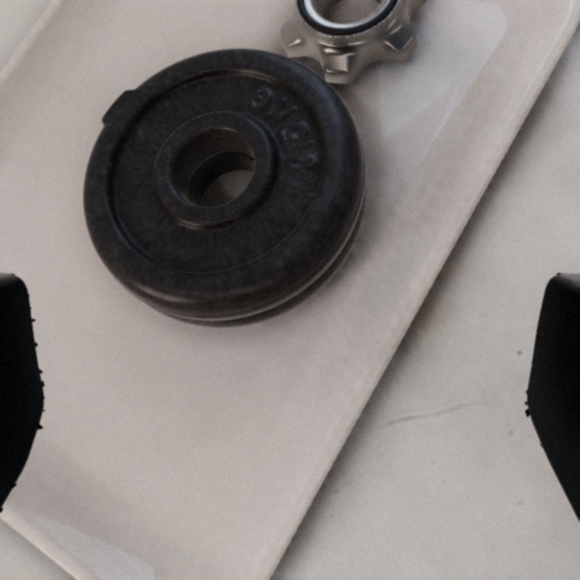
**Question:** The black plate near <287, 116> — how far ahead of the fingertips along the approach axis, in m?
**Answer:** roughly 0.129 meters

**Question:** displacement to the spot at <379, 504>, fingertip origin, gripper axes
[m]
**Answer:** 0.027 meters to the right, 0.097 meters down, 0.069 meters forward

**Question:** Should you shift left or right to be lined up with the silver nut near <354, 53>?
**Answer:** right

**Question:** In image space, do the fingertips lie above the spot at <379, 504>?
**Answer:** yes

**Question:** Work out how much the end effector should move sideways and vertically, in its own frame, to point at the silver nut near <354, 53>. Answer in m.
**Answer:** 0.023 meters to the right, 0.024 meters up

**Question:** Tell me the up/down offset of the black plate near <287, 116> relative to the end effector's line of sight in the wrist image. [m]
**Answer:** 0.008 meters up

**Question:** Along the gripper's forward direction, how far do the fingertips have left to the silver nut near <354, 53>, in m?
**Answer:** roughly 0.161 meters

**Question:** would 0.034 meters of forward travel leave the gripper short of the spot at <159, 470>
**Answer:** yes

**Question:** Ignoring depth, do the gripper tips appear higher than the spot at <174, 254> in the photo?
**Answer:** no

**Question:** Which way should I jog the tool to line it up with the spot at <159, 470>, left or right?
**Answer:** left

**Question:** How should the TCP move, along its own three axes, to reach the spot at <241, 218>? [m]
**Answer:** 0.014 meters to the left, 0.019 meters down, 0.107 meters forward

